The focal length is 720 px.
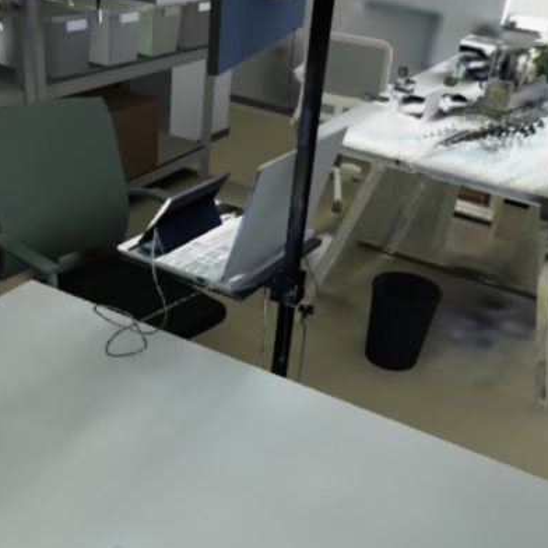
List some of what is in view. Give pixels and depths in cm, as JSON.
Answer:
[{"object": "tablet", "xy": [172, 221], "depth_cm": 141.8}]

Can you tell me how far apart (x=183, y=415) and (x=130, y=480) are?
0.16m

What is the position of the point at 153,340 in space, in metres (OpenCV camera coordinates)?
(-0.223, 0.125, 1.320)

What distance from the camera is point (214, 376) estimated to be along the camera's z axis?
48.87 inches

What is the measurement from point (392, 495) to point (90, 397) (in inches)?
19.67

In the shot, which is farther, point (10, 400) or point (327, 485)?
point (10, 400)

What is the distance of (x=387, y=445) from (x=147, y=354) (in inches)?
17.76

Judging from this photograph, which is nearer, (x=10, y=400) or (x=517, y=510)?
(x=517, y=510)

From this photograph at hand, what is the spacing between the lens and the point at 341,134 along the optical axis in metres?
1.42

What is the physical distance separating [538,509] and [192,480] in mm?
509

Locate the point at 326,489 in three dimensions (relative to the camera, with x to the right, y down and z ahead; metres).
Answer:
(0.076, 0.314, 1.026)

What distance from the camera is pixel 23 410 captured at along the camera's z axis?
110.4 cm

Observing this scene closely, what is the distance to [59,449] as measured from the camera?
1.04m

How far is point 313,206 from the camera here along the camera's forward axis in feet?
4.96

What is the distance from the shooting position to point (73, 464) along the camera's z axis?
3.319ft

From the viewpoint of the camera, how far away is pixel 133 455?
1.04 meters

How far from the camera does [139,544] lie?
0.90 meters
